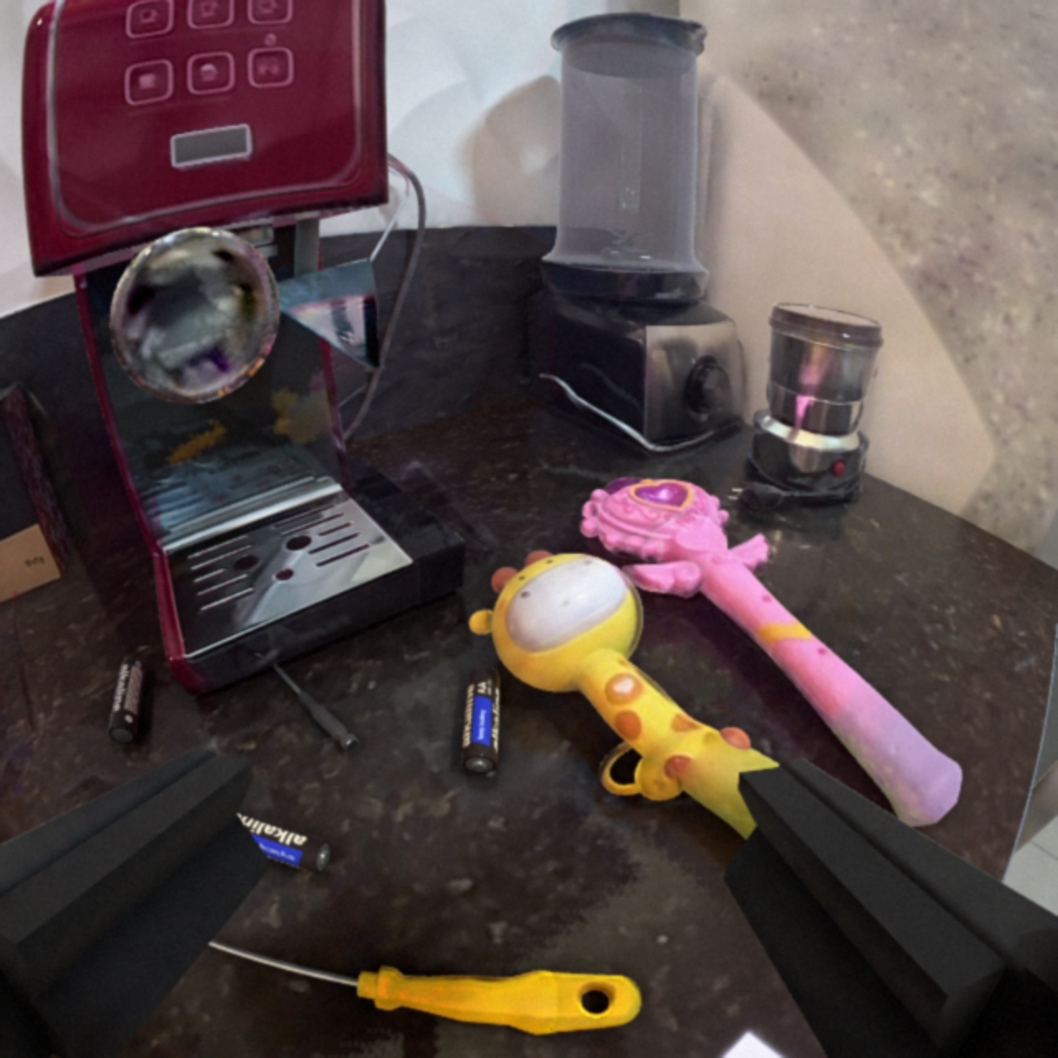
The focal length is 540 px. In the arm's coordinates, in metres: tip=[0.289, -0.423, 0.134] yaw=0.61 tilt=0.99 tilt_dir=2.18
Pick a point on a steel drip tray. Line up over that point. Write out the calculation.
Steel drip tray: at (194, 625)
Going straight down, the gripper lands at: (507, 936)
Offset right in the image ≈ -0.150 m
Offset up in the image ≈ 0.108 m
Image right, in the arm's axes = (cos(yaw), sin(yaw)) = (cos(0.61), sin(0.61)) = (0.820, 0.573)
Image up, in the arm's axes = (-sin(yaw), cos(yaw)) = (-0.573, 0.820)
Move = offset right * image right + offset up * image up = -0.150 * (0.820, 0.573) + 0.108 * (-0.573, 0.820) = (-0.185, 0.003) m
Target = tip + move = (0.289, -0.423) + (-0.185, 0.003) = (0.104, -0.420) m
Distance to move = sqrt((-0.185)^2 + 0.003^2) = 0.185 m
Lined up before moving (within 0.02 m)? 0.185 >= 0.02, so no
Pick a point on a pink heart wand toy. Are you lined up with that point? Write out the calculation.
Pink heart wand toy: at (921, 784)
Going straight down, the gripper lands at: (507, 936)
Offset right in the image ≈ 0.156 m
Offset up in the image ≈ 0.028 m
Image right, in the arm's axes = (cos(yaw), sin(yaw)) = (cos(0.61), sin(0.61)) = (0.820, 0.573)
Image up, in the arm's axes = (-sin(yaw), cos(yaw)) = (-0.573, 0.820)
Move = offset right * image right + offset up * image up = 0.156 * (0.820, 0.573) + 0.028 * (-0.573, 0.820) = (0.112, 0.112) m
Target = tip + move = (0.289, -0.423) + (0.112, 0.112) = (0.401, -0.311) m
Distance to move = sqrt(0.112^2 + 0.112^2) = 0.158 m
Lined up (within 0.02 m)? 0.158 >= 0.02, so no
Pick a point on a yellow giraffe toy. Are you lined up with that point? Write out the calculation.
Yellow giraffe toy: at (552, 602)
Going straight down, the gripper lands at: (507, 936)
Offset right in the image ≈ 0.016 m
Offset up in the image ≈ 0.117 m
Image right, in the arm's axes = (cos(yaw), sin(yaw)) = (cos(0.61), sin(0.61)) = (0.820, 0.573)
Image up, in the arm's axes = (-sin(yaw), cos(yaw)) = (-0.573, 0.820)
Move = offset right * image right + offset up * image up = 0.016 * (0.820, 0.573) + 0.117 * (-0.573, 0.820) = (-0.054, 0.105) m
Target = tip + move = (0.289, -0.423) + (-0.054, 0.105) = (0.235, -0.318) m
Distance to move = sqrt((-0.054)^2 + 0.105^2) = 0.118 m
Lined up (within 0.02 m)? 0.118 >= 0.02, so no
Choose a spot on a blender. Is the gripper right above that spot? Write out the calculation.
Blender: at (635, 344)
Going straight down, the gripper lands at: (507, 936)
Offset right in the image ≈ 0.095 m
Offset up in the image ≈ 0.396 m
Image right, in the arm's axes = (cos(yaw), sin(yaw)) = (cos(0.61), sin(0.61)) = (0.820, 0.573)
Image up, in the arm's axes = (-sin(yaw), cos(yaw)) = (-0.573, 0.820)
Move = offset right * image right + offset up * image up = 0.095 * (0.820, 0.573) + 0.396 * (-0.573, 0.820) = (-0.149, 0.379) m
Target = tip + move = (0.289, -0.423) + (-0.149, 0.379) = (0.140, -0.044) m
Distance to move = sqrt((-0.149)^2 + 0.379^2) = 0.407 m
Lined up (within 0.02 m)? 0.407 >= 0.02, so no
